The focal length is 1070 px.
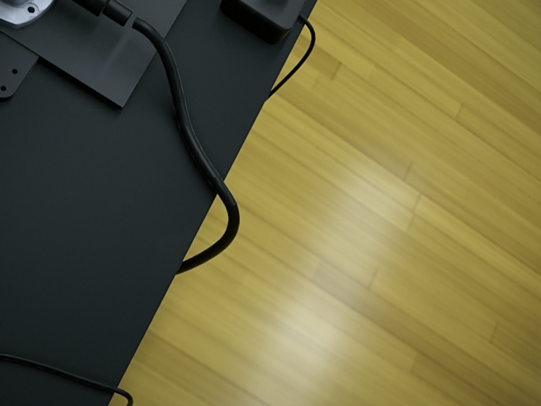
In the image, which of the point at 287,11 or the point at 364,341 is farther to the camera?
the point at 364,341

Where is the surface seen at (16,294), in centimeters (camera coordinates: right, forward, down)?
(-26.8, 112.9, 9.7)

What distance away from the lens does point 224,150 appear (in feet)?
4.22

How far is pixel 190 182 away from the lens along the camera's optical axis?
1255mm

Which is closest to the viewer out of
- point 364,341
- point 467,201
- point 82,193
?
point 82,193

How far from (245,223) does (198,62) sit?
3.136ft

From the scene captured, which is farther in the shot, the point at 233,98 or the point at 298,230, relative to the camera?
the point at 298,230

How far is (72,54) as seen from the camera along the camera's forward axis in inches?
48.38

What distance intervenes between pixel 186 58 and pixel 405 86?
1.30 m

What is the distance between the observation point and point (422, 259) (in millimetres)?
2397

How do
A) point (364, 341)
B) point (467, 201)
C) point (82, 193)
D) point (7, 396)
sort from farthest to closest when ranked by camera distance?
point (467, 201), point (364, 341), point (82, 193), point (7, 396)

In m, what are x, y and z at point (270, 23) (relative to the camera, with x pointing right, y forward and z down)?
(0.000, 1.323, -0.222)

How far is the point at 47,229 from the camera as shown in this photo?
3.824 feet

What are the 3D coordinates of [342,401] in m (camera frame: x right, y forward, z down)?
(0.149, 2.203, 0.409)

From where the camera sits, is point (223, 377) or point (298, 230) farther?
point (298, 230)

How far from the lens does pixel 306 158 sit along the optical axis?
235.5 centimetres

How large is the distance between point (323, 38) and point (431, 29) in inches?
12.36

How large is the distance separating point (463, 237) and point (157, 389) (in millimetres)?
828

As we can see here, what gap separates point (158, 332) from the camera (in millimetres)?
2087

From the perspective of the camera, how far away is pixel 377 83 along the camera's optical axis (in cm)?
250.3

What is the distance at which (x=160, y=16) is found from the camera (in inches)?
50.95

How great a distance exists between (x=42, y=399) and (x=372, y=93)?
60.28 inches

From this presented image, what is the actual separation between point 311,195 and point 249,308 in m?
0.31
